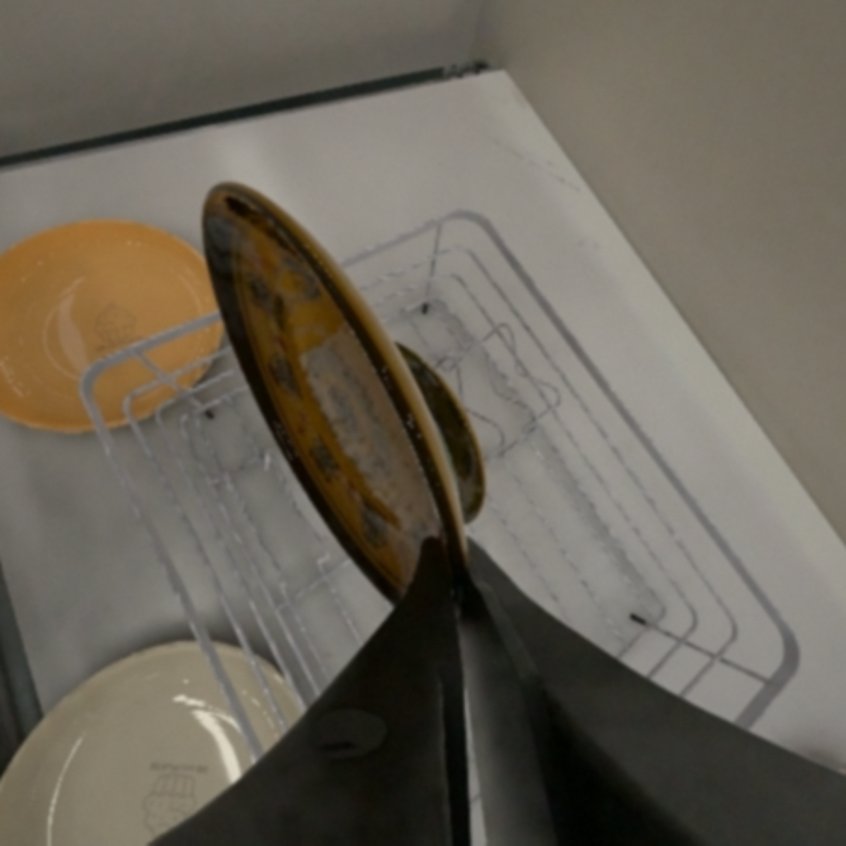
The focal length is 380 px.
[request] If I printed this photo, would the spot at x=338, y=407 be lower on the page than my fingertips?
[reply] no
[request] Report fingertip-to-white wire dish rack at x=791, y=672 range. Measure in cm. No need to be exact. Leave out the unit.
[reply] 31
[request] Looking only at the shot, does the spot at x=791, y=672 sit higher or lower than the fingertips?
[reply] lower
